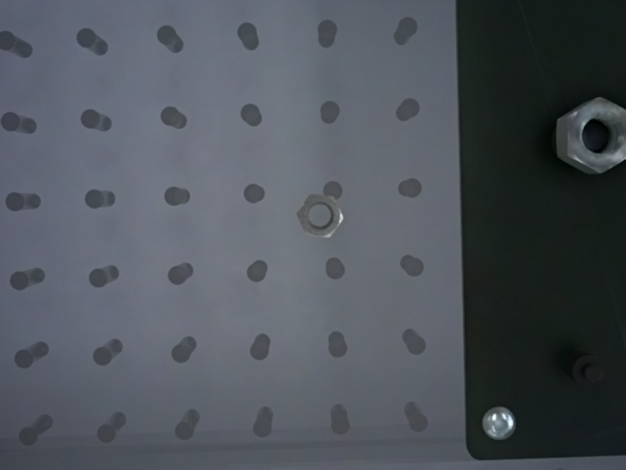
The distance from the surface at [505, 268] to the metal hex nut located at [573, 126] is 4.9 centimeters.
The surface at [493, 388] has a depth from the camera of 23.4 centimeters.
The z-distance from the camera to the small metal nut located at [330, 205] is 22.7 centimeters.
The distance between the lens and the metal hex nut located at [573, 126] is 20.8 centimeters.
